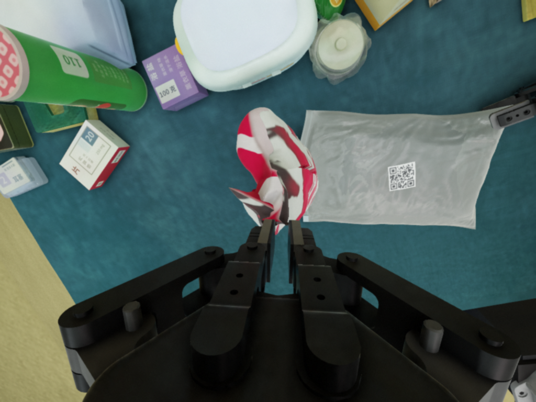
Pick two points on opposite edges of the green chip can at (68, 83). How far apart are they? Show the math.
Real span ≈ 7.0 cm
Opposite edges: (62, 105), (79, 51)
Span in the image = √((79 - 62)² + (105 - 51)²) = 57 px
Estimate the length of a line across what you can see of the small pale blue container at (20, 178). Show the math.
Real span ≈ 6.8 cm
Opposite edges: (12, 157), (26, 191)
Span in the image = √((26 - 12)² + (191 - 157)²) = 37 px
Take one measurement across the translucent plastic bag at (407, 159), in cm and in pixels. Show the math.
Real span ≈ 17.0 cm
Opposite edges: (406, 113), (409, 224)
Span in the image = √((409 - 406)² + (224 - 113)²) = 111 px
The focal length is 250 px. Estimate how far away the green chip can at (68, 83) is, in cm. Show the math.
Distance = focal length · real span / span in the image = 250 · 7.0 / 57 = 30.7 cm
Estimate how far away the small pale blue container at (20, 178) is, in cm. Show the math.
Distance = focal length · real span / span in the image = 250 · 6.8 / 37 = 45.9 cm
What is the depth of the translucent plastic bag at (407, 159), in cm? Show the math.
Distance = focal length · real span / span in the image = 250 · 17.0 / 111 = 38.3 cm
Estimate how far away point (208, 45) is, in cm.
27.7
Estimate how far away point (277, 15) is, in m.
0.261
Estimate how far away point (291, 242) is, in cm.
12.2
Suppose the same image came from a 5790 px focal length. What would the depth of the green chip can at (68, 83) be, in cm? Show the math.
Distance = focal length · real span / span in the image = 5790 · 7.0 / 57 = 711.1 cm
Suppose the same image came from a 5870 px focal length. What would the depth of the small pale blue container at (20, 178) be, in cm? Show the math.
Distance = focal length · real span / span in the image = 5870 · 6.8 / 37 = 1078.8 cm
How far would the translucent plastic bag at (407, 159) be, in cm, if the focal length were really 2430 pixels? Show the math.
Distance = focal length · real span / span in the image = 2430 · 17.0 / 111 = 372.2 cm
